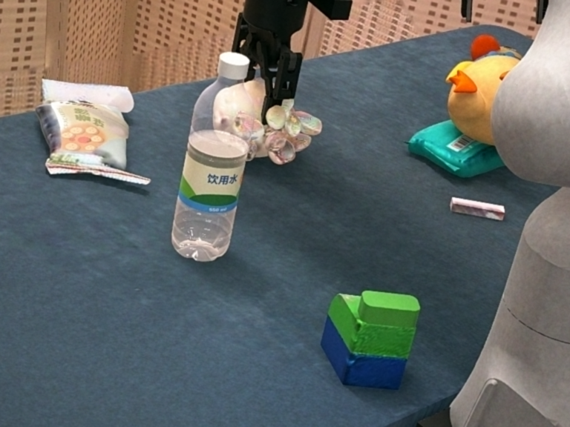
The clear water bottle at [204, 173] less wide than 0.1 metres?
Yes.
Which is closer to the camera if you compare the clear water bottle at [204, 173] and the white printed snack bag at [81, 127]?
The clear water bottle is closest.
